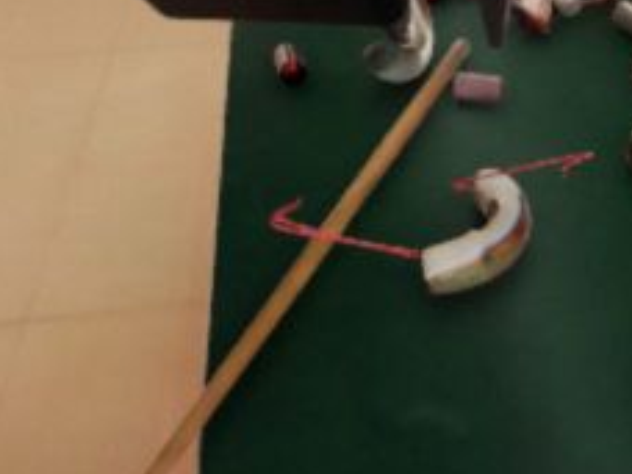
- the spot at pixel <70, 62> → the long wooden stick near <275, 309> length: 190 centimeters
- z offset the spot at pixel <70, 62> from the spot at pixel <84, 370>: 71 centimeters
- the spot at pixel <56, 156> or the long wooden stick near <275, 309> in front: The long wooden stick near <275, 309>
- shallower of the spot at pixel <189, 273> and the spot at pixel <414, 472>: The spot at pixel <414, 472>
- the spot at pixel <245, 248> camera distance: 33 centimeters
- the spot at pixel <414, 472> ↔ the spot at pixel <117, 214> distance: 146 centimeters
- lens-to-spot at pixel <117, 214> distance: 166 centimeters
